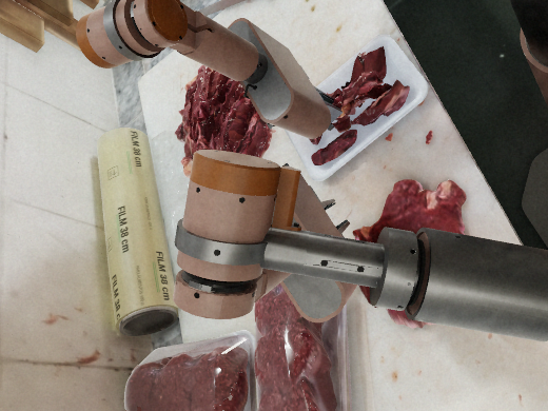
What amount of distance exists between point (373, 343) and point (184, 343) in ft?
1.047

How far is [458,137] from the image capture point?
64.6cm

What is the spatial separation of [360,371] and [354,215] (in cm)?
20.2

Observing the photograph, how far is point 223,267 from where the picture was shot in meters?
0.311

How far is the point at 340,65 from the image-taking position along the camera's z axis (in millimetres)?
803

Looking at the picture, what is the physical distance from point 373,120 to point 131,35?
1.198 ft

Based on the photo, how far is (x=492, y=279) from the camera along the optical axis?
0.992 ft

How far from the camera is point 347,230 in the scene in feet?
2.327

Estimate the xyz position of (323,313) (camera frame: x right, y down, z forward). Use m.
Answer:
(0.044, 0.094, 0.460)

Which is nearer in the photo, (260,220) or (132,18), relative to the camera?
(260,220)

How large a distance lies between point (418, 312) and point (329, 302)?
151 mm

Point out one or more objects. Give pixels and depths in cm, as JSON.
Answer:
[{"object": "beef strip", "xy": [366, 82], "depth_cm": 68.4}]

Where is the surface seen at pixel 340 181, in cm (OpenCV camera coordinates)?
(9.6, -3.4, 74.0)

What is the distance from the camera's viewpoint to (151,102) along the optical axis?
1.065 meters

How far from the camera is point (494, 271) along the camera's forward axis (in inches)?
11.96

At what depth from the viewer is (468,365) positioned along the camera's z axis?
558 mm

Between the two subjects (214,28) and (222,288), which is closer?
(222,288)

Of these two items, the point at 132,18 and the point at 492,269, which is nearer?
the point at 492,269
